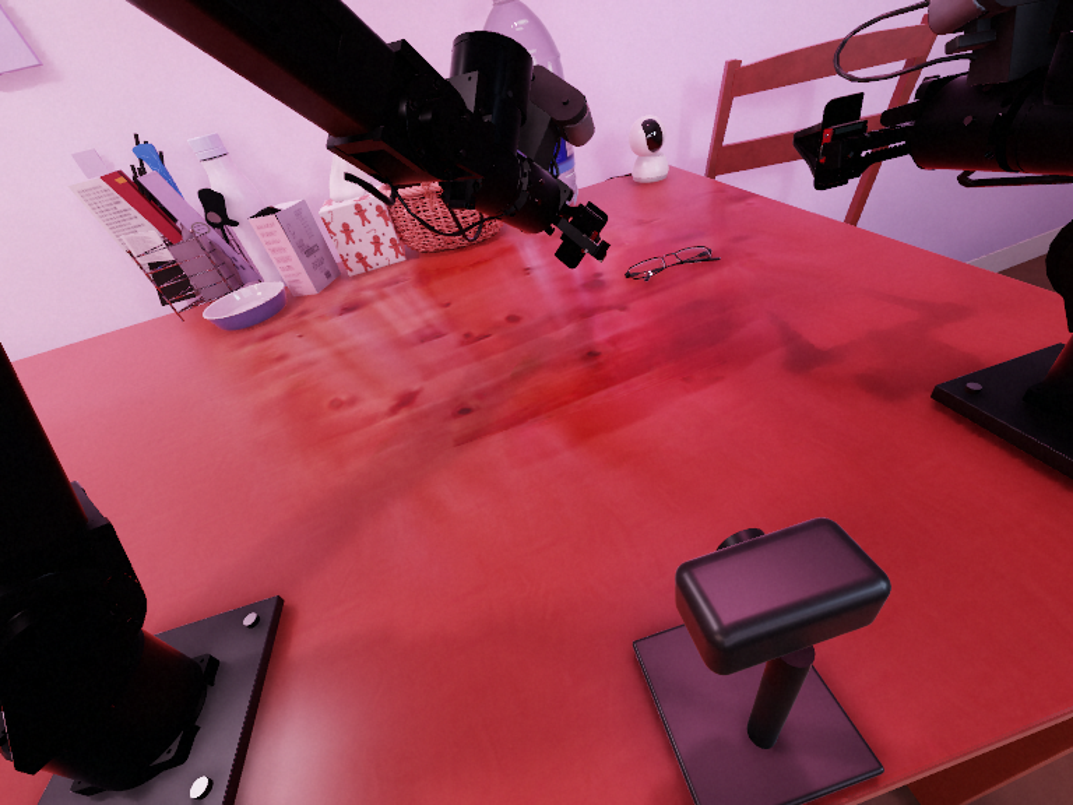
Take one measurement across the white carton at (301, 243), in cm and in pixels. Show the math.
Real size ≈ 10.3 cm
Opposite edges: (272, 261), (321, 232)
Size in pixels = sqrt((321 - 272)^2 + (261 - 232)^2) = 57 px
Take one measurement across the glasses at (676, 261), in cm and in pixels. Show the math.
Real size ≈ 12.7 cm
Opposite edges: (624, 276), (712, 251)
Size in pixels = sqrt((712 - 624)^2 + (276 - 251)^2) = 91 px
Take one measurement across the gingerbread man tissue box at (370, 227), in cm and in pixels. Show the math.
Real size ≈ 11.6 cm
Opposite edges: (334, 244), (391, 219)
Size in pixels = sqrt((391 - 334)^2 + (244 - 219)^2) = 62 px
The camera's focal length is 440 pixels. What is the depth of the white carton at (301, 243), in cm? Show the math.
Depth = focal length * real size / size in pixels = 440 * 10.3 / 57 = 79.5 cm
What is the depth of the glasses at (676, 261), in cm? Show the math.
Depth = focal length * real size / size in pixels = 440 * 12.7 / 91 = 61.4 cm
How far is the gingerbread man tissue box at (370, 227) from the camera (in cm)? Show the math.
Depth = focal length * real size / size in pixels = 440 * 11.6 / 62 = 82.3 cm
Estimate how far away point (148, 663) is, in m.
0.227
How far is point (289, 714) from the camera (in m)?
0.255
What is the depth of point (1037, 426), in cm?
28.3
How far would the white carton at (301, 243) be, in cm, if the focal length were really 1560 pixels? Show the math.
Depth = focal length * real size / size in pixels = 1560 * 10.3 / 57 = 281.9 cm
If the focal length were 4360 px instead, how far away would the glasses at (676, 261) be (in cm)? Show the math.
Depth = focal length * real size / size in pixels = 4360 * 12.7 / 91 = 608.5 cm
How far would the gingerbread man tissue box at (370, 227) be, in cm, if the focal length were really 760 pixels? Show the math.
Depth = focal length * real size / size in pixels = 760 * 11.6 / 62 = 142.2 cm
